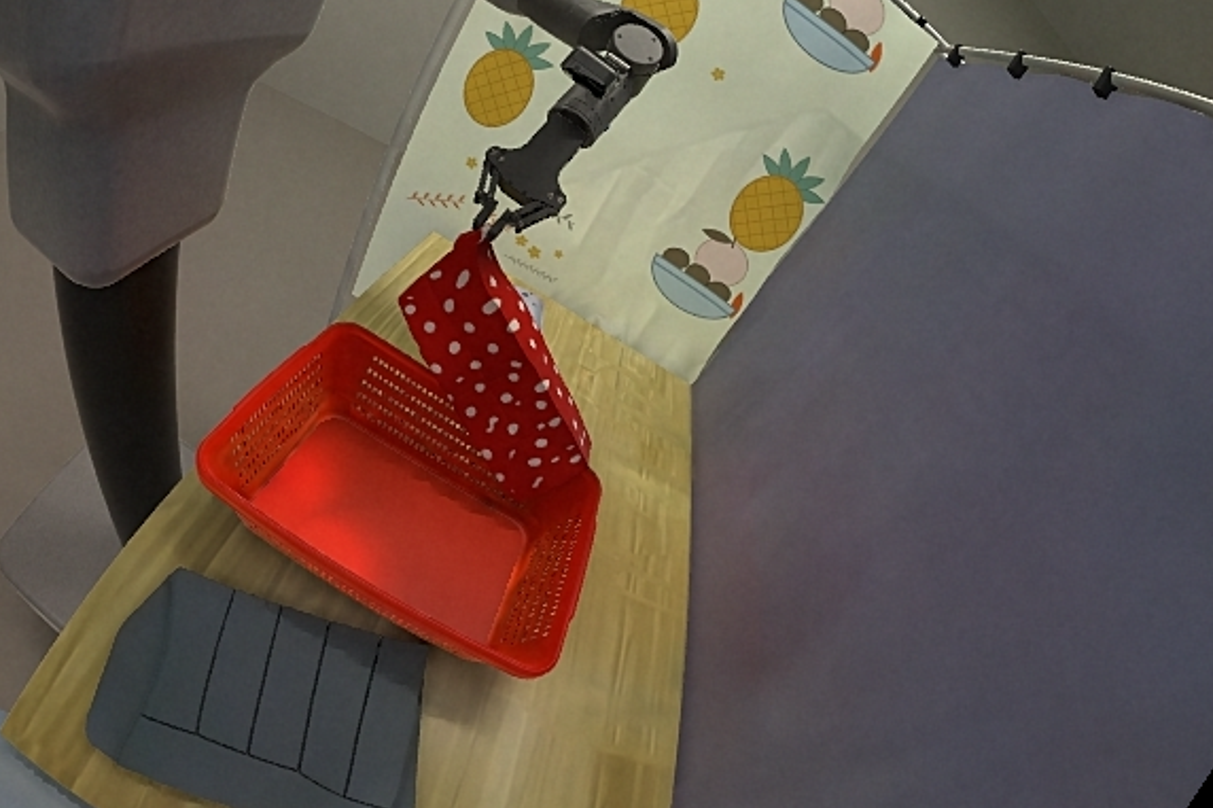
(1) need distance the grey pleated skirt at pixel 213,719 to the red polka dot skirt at pixel 539,425
Solution: about 41.7 cm
(2) hey which is further back, the grey pleated skirt at pixel 213,719 or the red polka dot skirt at pixel 539,425
Solution: the red polka dot skirt
(3) How long is the red polka dot skirt at pixel 539,425, measured along its longest visible side?
Solution: about 26.9 cm
(4) How far off is the red plastic basket at pixel 380,516 from whoever took this picture?
Solution: about 51.8 cm
(5) 20 cm of clearance, enough for the red polka dot skirt at pixel 539,425?
Solution: yes
